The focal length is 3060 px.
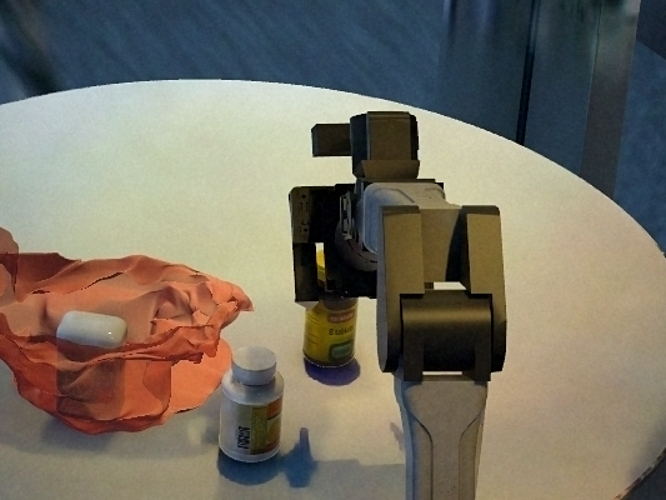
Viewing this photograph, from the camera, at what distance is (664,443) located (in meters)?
2.81

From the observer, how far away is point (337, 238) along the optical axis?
2.66 m

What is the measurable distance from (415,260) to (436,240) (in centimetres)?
4.7

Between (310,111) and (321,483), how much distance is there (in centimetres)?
67.5

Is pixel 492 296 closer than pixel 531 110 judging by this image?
Yes

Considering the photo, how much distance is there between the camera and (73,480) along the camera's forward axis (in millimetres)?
2703

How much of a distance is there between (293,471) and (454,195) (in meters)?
0.52

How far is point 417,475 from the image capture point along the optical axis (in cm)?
227.5

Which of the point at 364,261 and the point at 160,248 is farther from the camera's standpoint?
the point at 160,248

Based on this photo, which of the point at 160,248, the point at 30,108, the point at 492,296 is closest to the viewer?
the point at 492,296

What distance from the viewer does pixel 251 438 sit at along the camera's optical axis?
107.26 inches

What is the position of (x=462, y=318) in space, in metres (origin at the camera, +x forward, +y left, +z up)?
(2.269, -0.096, -0.050)

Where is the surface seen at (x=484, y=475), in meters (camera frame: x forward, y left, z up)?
(2.746, -0.136, -0.202)

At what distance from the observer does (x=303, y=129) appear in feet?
10.70

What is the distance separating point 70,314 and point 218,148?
1.675 feet

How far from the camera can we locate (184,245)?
304.8 cm

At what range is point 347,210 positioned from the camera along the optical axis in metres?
2.54

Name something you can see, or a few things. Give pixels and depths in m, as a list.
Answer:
- orange plastic bag (148, 383): 2.753 m
- bottle (254, 433): 2.722 m
